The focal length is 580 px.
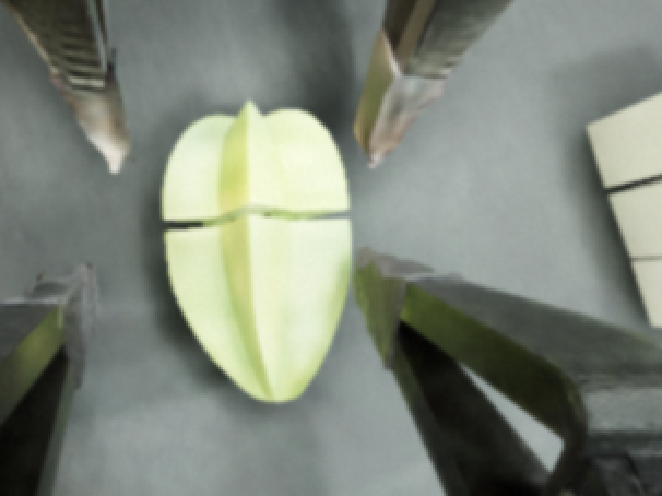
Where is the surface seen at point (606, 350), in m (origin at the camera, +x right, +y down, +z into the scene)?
(0.036, 0.014, 0.091)

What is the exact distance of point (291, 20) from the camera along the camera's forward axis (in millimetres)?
189

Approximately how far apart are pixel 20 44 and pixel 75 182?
0.048 m

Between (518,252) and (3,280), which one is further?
(518,252)

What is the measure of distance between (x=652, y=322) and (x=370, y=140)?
0.109 metres

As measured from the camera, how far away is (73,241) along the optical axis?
6.52 inches

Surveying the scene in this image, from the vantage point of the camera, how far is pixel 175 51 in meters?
0.179

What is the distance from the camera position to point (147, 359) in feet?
0.553

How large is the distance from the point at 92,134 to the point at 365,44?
0.096 meters

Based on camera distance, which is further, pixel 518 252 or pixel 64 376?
pixel 518 252

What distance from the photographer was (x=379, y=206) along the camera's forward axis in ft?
0.626

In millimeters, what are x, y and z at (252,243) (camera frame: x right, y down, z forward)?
(-20, -1, 136)

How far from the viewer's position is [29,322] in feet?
0.320

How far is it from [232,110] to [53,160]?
2.31 inches

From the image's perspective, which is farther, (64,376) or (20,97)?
(20,97)

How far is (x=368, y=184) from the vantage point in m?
0.191

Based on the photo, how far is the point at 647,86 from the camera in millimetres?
216

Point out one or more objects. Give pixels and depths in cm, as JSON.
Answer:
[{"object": "green toy star fruit", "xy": [261, 171], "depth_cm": 14.2}]
